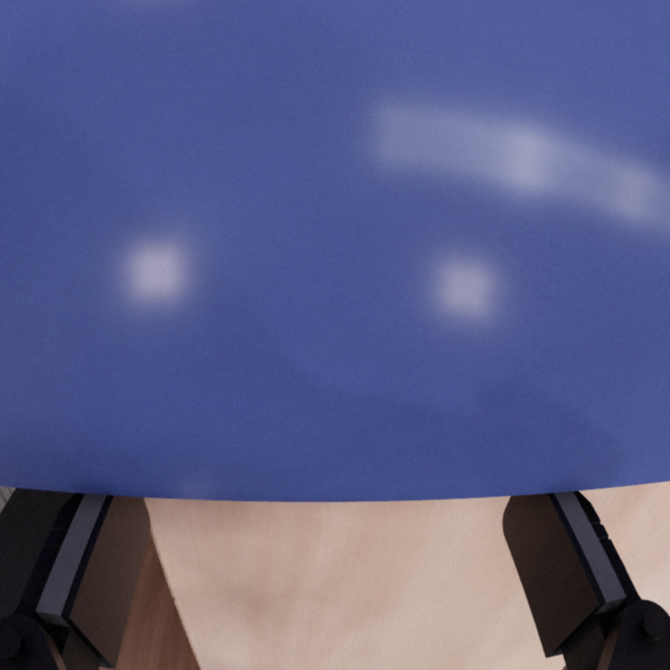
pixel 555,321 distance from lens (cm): 6.0
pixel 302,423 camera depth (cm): 6.5
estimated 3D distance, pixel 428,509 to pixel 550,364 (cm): 8.2
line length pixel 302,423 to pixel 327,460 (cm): 0.8
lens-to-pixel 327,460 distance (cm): 6.9
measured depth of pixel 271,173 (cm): 5.0
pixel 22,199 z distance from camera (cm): 4.7
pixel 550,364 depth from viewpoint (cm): 6.3
